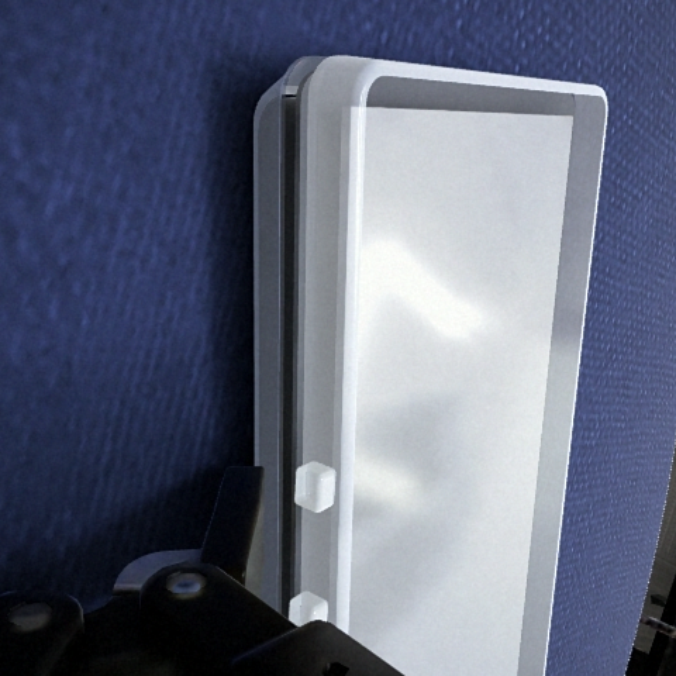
Relative to where the gripper currently aims, the spot at pixel (x=641, y=554) lies 10 centimetres right and 11 centimetres down.
Depth-wise, along the approach, the spot at pixel (x=621, y=509) lies in front of the fingers by 13 centimetres.
Relative to where the gripper currently aims, the spot at pixel (x=621, y=509) lies 8 centimetres right and 8 centimetres down.
The distance separating the spot at pixel (x=576, y=545) from the fingertips is 14 centimetres.
